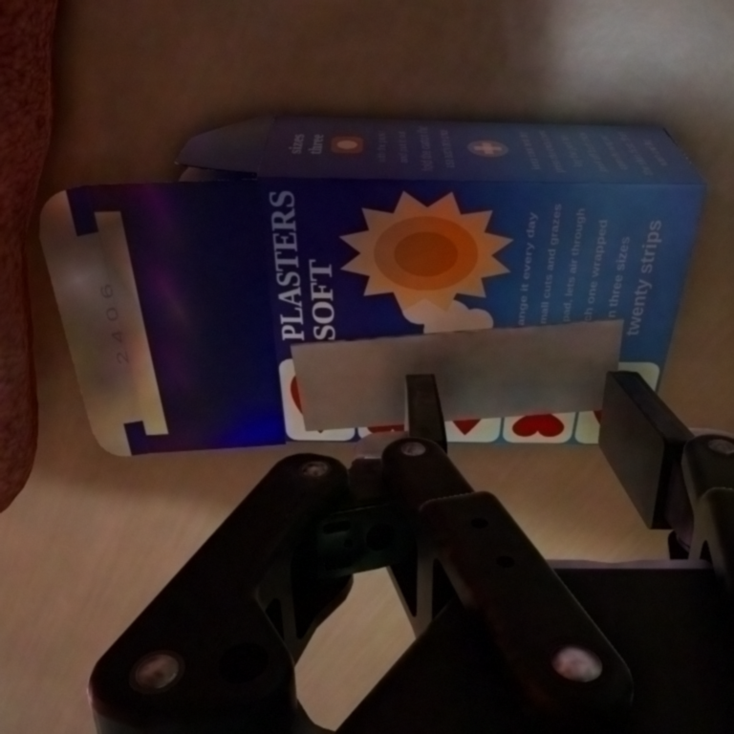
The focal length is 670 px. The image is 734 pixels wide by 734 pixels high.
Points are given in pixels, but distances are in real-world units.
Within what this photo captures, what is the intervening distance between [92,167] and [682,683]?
7.06 inches

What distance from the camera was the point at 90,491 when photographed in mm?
245

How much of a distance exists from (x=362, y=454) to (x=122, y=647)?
6.3cm

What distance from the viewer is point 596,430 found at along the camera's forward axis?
0.613 ft

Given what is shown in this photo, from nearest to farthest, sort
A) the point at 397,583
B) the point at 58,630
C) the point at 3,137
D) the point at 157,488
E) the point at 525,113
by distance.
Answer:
the point at 397,583 < the point at 3,137 < the point at 525,113 < the point at 157,488 < the point at 58,630

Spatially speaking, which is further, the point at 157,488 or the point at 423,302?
the point at 157,488

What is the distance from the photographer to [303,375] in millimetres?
175

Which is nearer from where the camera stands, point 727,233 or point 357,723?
point 357,723

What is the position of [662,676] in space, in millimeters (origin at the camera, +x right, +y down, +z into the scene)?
(35, 37, 79)

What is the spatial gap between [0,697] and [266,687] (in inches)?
12.23

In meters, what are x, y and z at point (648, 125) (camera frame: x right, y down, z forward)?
(0.074, -0.064, 0.176)

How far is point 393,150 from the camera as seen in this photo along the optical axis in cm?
16.0

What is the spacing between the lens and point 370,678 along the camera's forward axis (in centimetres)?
30.3

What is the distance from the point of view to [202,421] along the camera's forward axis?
0.180m

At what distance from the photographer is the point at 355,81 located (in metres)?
0.171

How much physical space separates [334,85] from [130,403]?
3.85 inches

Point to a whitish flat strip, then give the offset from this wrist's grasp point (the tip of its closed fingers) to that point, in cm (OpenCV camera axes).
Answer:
[467, 379], offset (-1.2, -0.6, 0.4)

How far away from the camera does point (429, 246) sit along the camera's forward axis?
158mm

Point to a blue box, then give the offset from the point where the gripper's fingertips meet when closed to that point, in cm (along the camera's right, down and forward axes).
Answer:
[523, 240], offset (-0.2, -3.9, -1.5)
